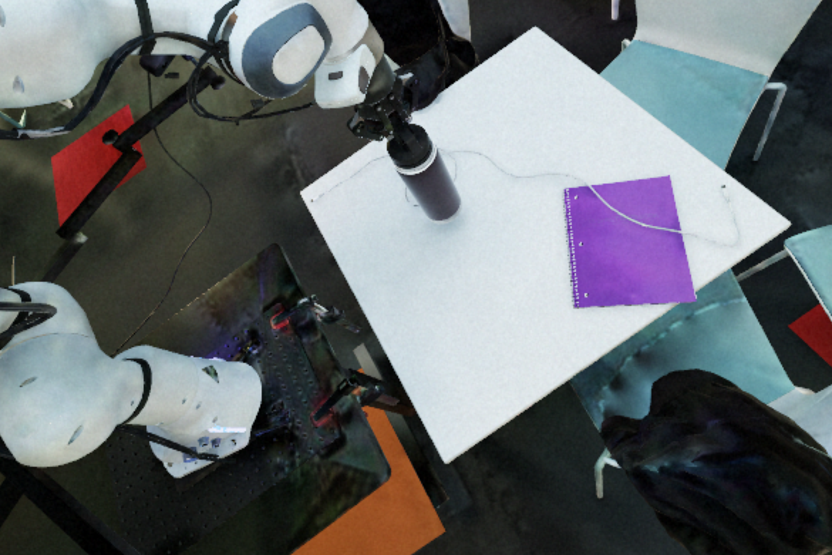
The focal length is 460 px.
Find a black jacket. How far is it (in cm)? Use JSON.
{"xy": [714, 507], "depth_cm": 56.1}
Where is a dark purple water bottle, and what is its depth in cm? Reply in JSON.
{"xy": [434, 202], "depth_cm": 90.5}
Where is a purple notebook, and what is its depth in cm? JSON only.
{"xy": [637, 262], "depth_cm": 86.4}
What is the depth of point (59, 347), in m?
0.531
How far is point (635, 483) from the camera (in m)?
0.623
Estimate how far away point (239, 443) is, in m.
0.800
